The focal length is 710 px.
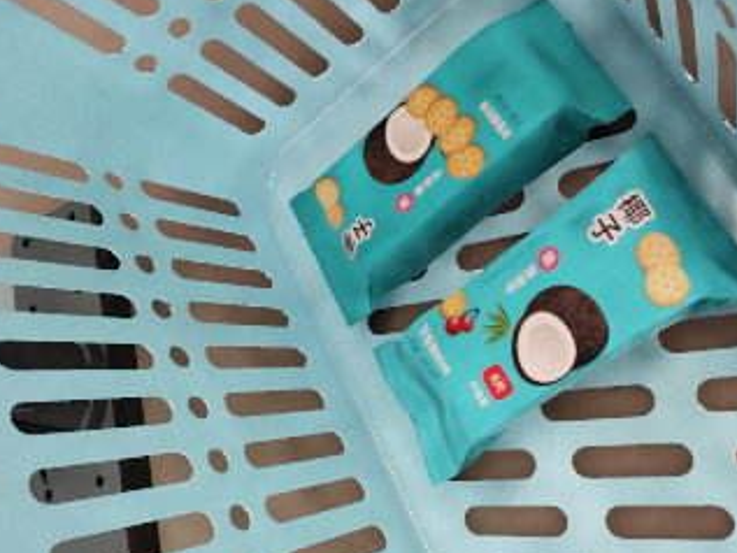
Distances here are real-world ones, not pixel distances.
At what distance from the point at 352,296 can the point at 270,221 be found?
0.078 m

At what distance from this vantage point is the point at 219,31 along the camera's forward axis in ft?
0.884

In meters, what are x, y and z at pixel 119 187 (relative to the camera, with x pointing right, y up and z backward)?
(-0.138, 0.049, -0.399)

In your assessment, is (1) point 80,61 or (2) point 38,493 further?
(2) point 38,493

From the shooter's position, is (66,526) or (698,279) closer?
(66,526)

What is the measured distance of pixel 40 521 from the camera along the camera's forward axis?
0.170 m

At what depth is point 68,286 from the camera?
0.724ft

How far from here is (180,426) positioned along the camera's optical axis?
8.65 inches

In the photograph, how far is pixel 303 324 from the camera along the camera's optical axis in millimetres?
303

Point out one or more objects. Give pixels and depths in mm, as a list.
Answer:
- teal packet [438,152]: 250 mm

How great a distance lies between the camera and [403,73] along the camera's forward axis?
1.010ft

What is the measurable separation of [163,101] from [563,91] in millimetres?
153

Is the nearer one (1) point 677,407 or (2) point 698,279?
(2) point 698,279

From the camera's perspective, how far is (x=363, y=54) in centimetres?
30.6

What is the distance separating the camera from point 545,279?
0.222m

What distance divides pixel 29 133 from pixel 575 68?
0.186m

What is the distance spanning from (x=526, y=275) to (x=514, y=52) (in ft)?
0.257

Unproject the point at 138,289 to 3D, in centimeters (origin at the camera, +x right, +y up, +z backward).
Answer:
(-7.8, -0.5, -24.3)
